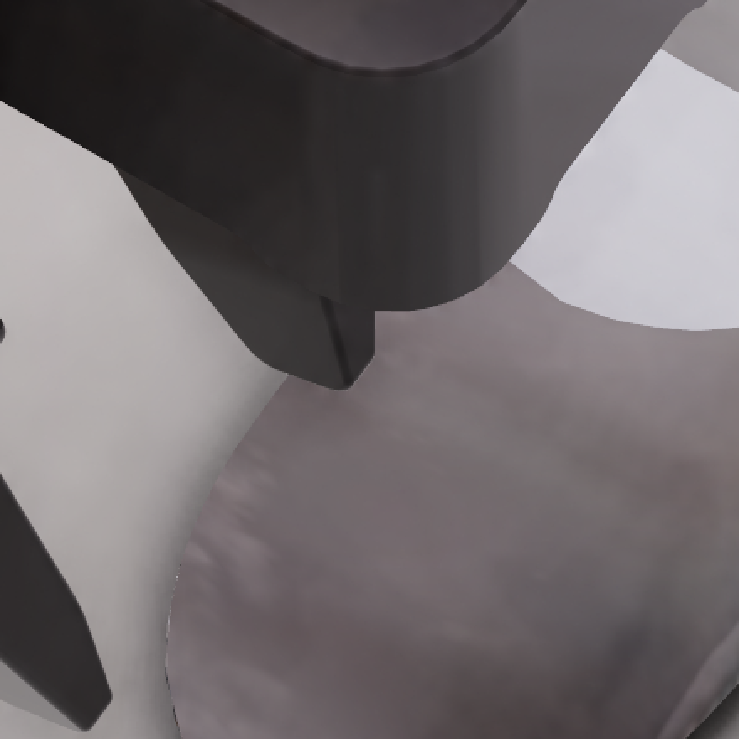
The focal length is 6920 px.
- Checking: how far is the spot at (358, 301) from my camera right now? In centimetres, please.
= 47.4
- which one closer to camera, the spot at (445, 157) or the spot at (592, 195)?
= spot at (445, 157)
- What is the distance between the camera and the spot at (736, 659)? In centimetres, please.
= 60.9
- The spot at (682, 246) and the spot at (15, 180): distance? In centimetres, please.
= 6.5
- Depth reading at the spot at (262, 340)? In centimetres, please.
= 59.0
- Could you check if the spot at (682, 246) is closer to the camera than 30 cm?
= No.
